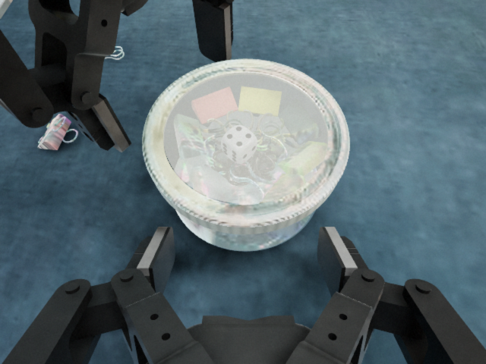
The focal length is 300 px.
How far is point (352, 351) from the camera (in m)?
0.084
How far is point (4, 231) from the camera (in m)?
0.185
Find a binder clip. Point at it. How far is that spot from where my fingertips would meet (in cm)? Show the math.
Where the fingertips would meet: at (246, 237), depth ~ 16.6 cm
Binder clip: at (53, 131), depth ~ 21.0 cm
Ahead = object depth - fingertip depth = 21.0 - 16.6 = 4.4 cm
Right of the fingertips ~ -13.5 cm
Down from the fingertips ~ -6.7 cm
Straight-line distance = sqrt(ahead**2 + right**2 + down**2) = sqrt(4.4**2 + (-13.5)**2 + (-6.7)**2) = 15.7 cm
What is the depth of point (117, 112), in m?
0.231
